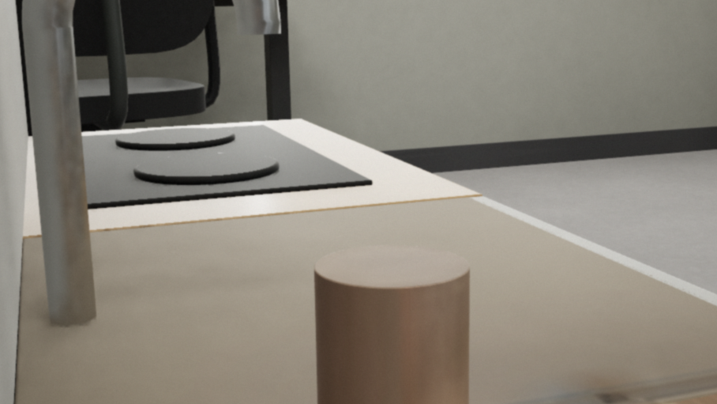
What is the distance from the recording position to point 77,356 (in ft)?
0.95

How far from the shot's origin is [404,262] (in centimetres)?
17.1

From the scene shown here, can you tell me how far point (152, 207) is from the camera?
498 millimetres

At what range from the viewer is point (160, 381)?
26.9cm

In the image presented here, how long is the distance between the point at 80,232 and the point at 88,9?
162.7 cm

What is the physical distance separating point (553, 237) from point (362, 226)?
90 millimetres

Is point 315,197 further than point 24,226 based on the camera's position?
Yes

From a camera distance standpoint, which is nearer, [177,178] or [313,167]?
[177,178]

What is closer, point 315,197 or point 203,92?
point 315,197

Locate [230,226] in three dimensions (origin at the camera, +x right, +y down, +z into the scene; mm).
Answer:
(-62, 12, 454)

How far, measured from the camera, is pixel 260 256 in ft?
1.31

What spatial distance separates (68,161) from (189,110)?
172.3cm

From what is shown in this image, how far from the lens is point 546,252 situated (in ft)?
1.30

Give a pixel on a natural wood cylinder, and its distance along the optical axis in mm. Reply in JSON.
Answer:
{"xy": [392, 355], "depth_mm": 159}

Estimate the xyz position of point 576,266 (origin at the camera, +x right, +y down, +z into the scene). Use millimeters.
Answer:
(88, 26, 375)

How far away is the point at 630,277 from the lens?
0.36 metres

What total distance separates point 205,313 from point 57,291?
5.0cm

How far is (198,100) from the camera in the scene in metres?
2.02
